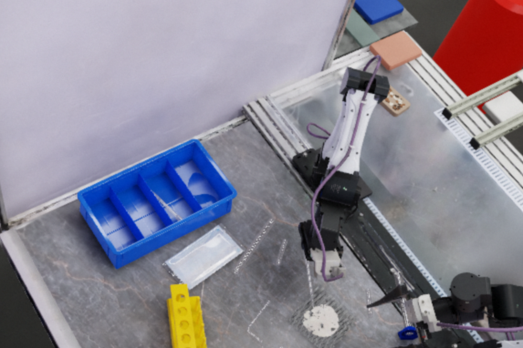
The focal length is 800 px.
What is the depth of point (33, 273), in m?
1.90
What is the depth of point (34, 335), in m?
2.61
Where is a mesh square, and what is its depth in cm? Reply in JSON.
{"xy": [325, 320], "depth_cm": 189.7}
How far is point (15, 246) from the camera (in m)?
1.94
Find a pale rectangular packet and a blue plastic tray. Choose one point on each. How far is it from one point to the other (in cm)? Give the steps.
Pale rectangular packet: at (218, 252), depth ≈ 196.3 cm
Blue plastic tray: at (206, 195), depth ≈ 205.3 cm
Gap across the image ≈ 14.2 cm
Depth gap = 205.3 − 196.3 = 9.0 cm
Straight-line distance = √(gap across the image² + depth gap²) = √(14.2² + 9.0²) = 16.8 cm
